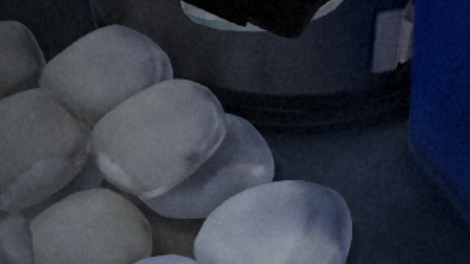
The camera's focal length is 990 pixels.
Prompt: How wide is the wrapped rice cake near x=185, y=112, so I know how far to open the claw? No need to be exact.
Response: approx. 10 cm

